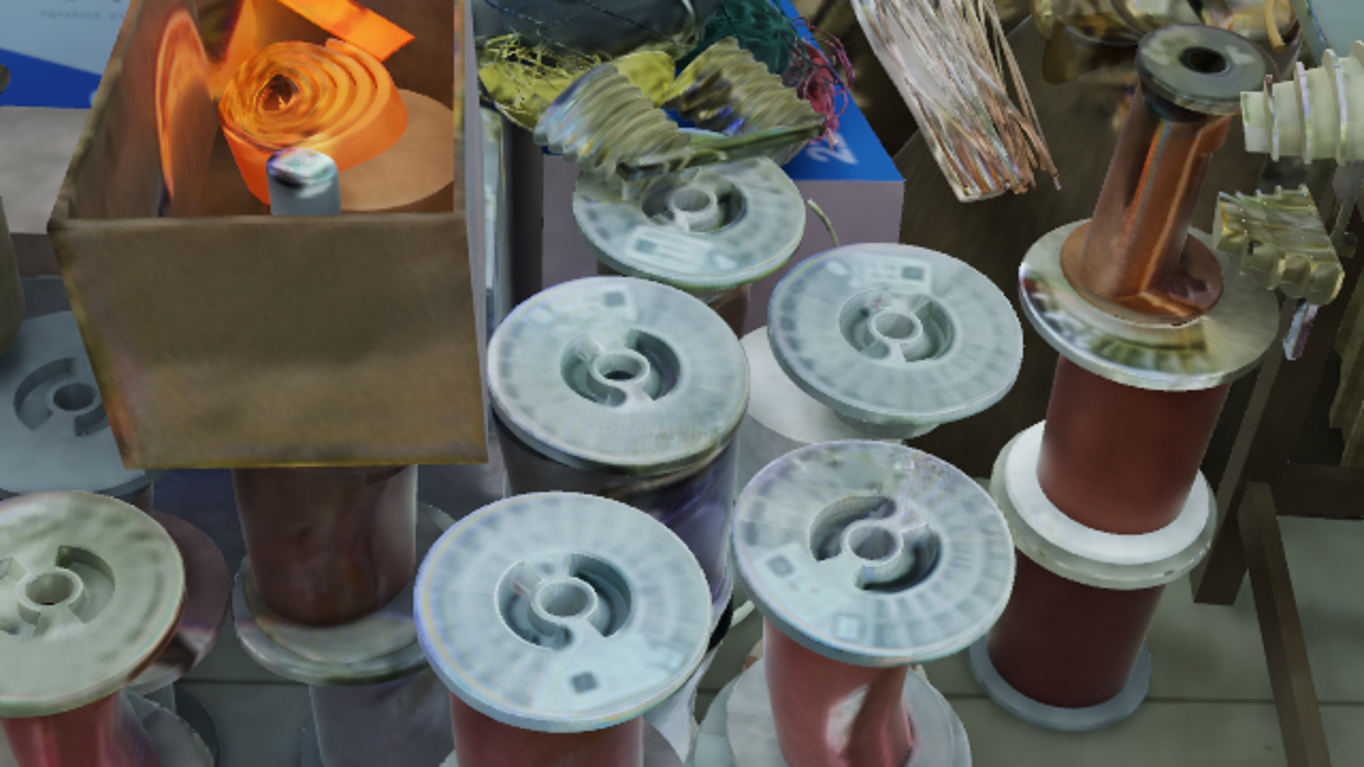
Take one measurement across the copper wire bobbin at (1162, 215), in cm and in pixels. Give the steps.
True size ≈ 23.5 cm
Endpoints: (1123, 319), (1232, 32)
Size in the image = √((1232 - 1123)² + (319 - 32)²) = 307 px
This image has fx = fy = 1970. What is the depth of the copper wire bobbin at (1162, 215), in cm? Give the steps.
Depth = focal length × true size / size in the image = 1970 × 23.5 / 307 = 150.8 cm
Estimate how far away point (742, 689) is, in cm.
154.7
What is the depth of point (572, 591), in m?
1.327
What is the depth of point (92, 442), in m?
1.399
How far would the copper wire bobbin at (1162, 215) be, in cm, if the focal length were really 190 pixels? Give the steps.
Depth = focal length × true size / size in the image = 190 × 23.5 / 307 = 14.5 cm
